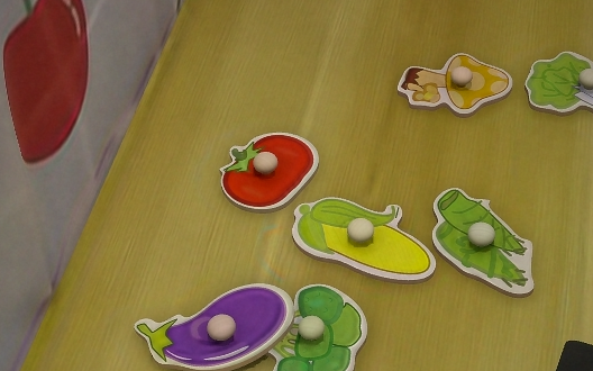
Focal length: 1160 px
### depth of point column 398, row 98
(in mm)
681

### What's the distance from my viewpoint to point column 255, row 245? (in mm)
610

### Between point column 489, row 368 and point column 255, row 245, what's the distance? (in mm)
139

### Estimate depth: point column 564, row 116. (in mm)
664

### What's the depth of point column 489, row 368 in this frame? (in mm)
552

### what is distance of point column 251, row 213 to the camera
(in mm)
626

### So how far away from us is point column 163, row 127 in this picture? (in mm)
674

